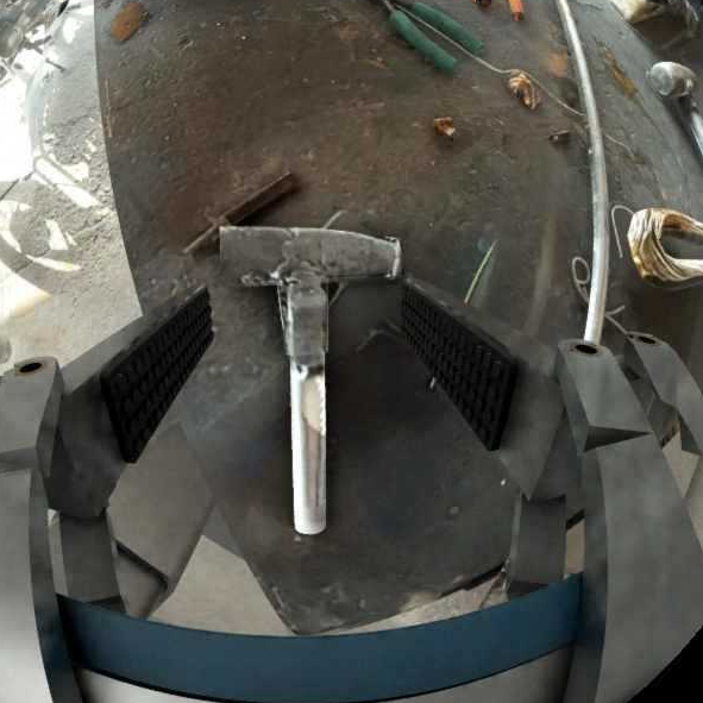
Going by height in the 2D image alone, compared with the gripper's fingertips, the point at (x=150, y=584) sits lower.
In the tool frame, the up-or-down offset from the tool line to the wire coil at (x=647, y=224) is 5 cm up.
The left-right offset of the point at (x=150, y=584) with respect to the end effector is 14 cm to the left.
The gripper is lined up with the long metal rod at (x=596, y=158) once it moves 23 cm to the right and 10 cm up.
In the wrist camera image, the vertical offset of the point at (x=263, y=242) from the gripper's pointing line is 2 cm up.
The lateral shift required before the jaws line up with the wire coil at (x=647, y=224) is 26 cm to the right.
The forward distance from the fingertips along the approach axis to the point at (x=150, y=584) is 3 cm.
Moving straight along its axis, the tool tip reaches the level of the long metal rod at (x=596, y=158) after 9 cm.
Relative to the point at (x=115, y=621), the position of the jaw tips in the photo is higher.
